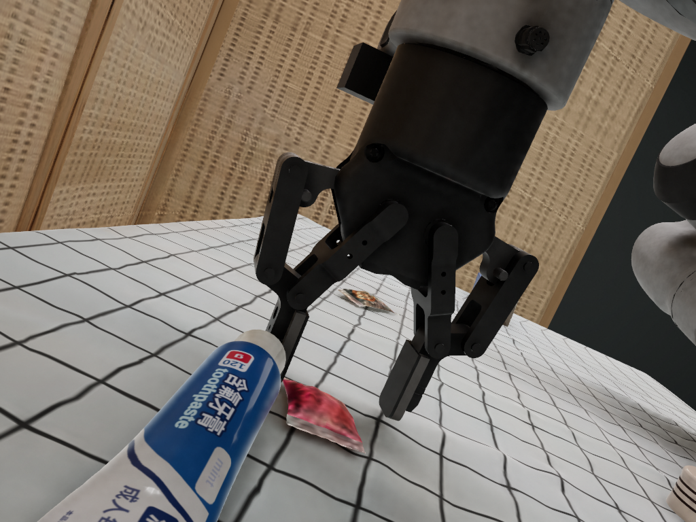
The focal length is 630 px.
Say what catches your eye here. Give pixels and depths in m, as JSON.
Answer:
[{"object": "brown wrapped candy", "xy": [361, 300], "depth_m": 0.617}, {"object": "red wrapped candy", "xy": [312, 402], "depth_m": 0.298}, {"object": "toothpaste tube", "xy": [194, 442], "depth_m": 0.194}]

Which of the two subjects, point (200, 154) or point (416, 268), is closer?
point (416, 268)

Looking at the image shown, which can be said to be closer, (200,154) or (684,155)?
(684,155)

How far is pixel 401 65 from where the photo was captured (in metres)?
0.276

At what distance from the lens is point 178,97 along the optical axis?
50.38 inches

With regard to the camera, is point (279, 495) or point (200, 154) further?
point (200, 154)

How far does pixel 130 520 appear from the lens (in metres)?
0.158

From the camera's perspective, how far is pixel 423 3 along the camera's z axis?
26.3 centimetres

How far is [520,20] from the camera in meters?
0.248

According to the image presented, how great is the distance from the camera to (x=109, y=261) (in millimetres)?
412

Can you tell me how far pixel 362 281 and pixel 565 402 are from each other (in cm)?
27.6

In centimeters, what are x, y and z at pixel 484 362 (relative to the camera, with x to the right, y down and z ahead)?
(13.3, 9.9, 61.5)

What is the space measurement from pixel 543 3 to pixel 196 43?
111.9 centimetres

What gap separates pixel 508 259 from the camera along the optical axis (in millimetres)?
316

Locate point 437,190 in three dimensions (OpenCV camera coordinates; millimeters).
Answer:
(41, -33, 293)

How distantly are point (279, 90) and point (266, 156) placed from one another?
13.7cm

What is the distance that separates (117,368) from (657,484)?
39.3 centimetres

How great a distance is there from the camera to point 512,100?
0.262 metres
